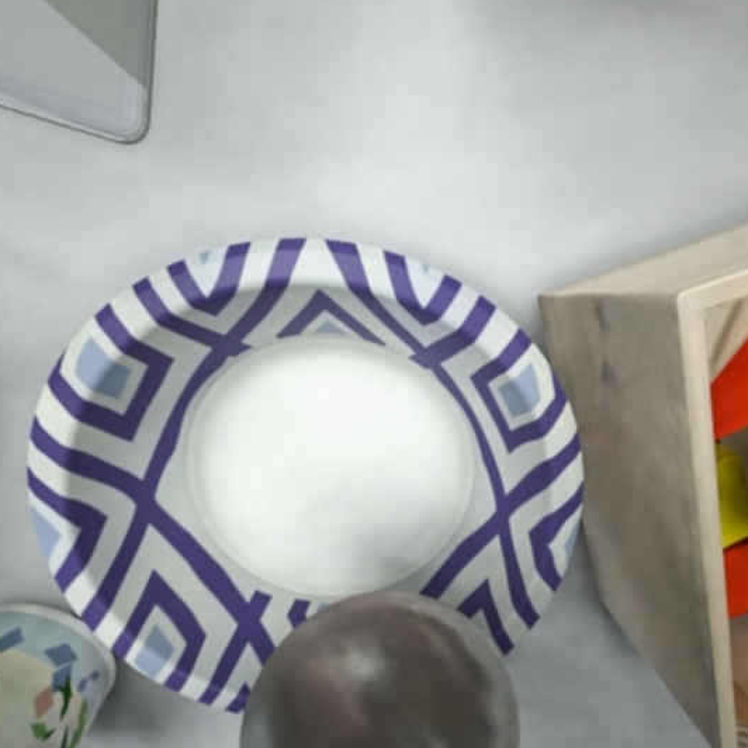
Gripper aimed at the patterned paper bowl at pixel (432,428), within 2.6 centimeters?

no

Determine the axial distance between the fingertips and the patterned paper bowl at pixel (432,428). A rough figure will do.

about 0.06 meters

